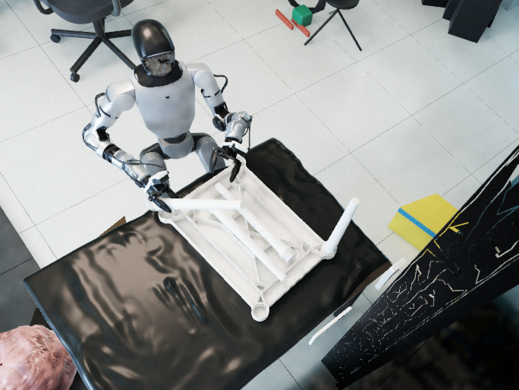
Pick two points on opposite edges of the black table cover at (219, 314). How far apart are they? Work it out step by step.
Real size ≈ 73.4 cm
Edge pixels: (135, 218), (266, 368)
Size in pixels = √((266 − 135)² + (368 − 218)²) = 199 px
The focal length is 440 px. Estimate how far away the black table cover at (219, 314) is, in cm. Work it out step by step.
Distance = focal length × real size / size in pixels = 440 × 73.4 / 199 = 162.3 cm
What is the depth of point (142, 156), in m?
1.803
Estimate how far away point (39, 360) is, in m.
1.764
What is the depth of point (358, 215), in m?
2.684
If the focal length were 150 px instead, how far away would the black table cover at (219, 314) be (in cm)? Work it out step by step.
Distance = focal length × real size / size in pixels = 150 × 73.4 / 199 = 55.3 cm
